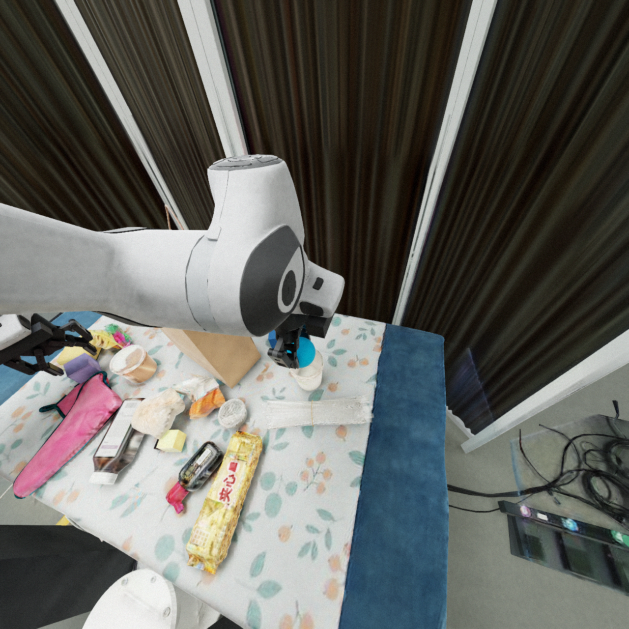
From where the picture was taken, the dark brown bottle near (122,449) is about 472 mm away.
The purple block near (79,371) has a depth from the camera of 602 mm.
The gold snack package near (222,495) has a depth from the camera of 409 mm.
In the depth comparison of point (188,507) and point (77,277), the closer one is point (77,277).
